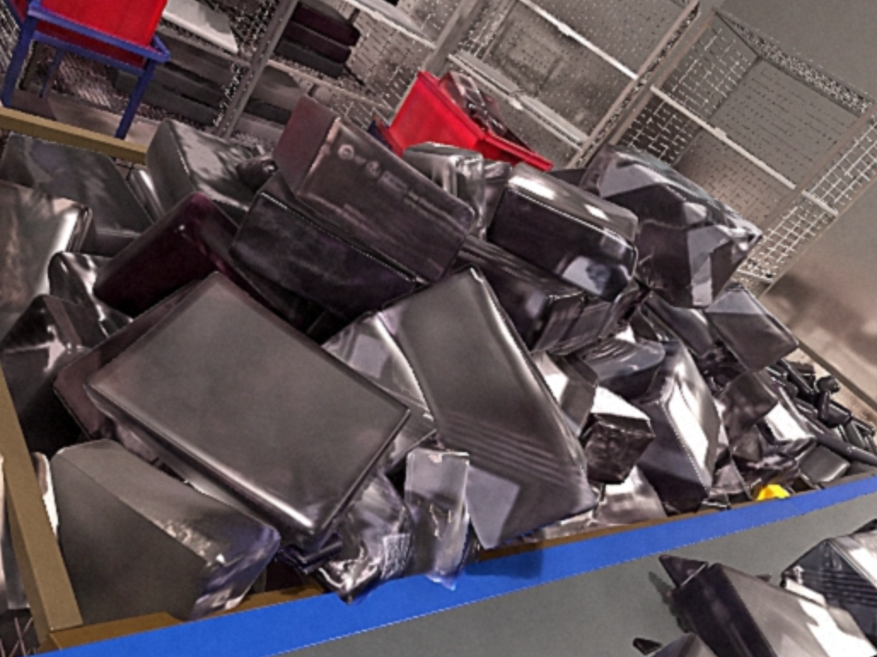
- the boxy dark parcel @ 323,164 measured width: 10.4 cm
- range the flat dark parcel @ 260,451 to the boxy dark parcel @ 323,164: 33.4 cm
